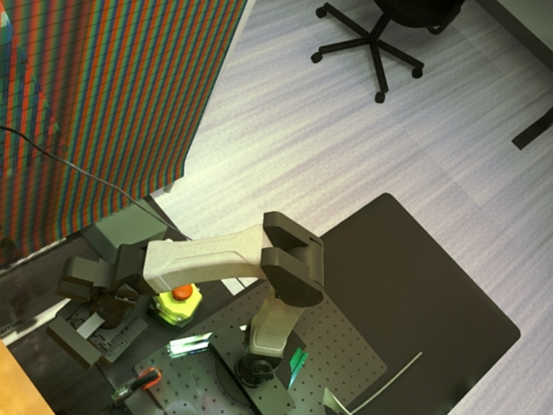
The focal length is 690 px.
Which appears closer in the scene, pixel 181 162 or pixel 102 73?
pixel 102 73

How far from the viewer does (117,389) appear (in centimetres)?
123.9

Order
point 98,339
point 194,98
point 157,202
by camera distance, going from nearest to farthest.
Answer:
point 98,339 → point 194,98 → point 157,202

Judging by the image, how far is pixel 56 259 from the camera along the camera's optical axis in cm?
226.3

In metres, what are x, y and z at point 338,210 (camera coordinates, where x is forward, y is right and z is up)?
(2.872, 0.260, -0.010)

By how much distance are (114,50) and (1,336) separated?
988 mm

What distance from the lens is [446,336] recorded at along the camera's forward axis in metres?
1.600

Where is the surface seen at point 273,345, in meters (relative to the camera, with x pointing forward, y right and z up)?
(1.139, -0.004, -0.229)

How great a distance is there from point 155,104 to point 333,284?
77.0 centimetres

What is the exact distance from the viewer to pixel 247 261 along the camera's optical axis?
3.063 ft

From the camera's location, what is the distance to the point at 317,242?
3.291 feet

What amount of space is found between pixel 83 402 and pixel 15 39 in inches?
45.25

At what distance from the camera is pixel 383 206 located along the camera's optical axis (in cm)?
176.1

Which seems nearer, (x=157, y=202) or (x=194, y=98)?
(x=194, y=98)

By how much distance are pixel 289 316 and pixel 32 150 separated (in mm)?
930

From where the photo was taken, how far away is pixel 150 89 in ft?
6.118

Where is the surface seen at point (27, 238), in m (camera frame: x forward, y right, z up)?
(2.000, -0.732, -0.092)

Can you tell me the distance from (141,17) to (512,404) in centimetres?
200.6

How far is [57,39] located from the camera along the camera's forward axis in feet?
4.718

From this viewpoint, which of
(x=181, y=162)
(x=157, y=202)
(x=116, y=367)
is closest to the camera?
(x=116, y=367)

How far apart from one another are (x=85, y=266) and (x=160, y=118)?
1.067 meters

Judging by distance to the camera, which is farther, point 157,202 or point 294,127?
point 294,127

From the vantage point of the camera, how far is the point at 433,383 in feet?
4.960
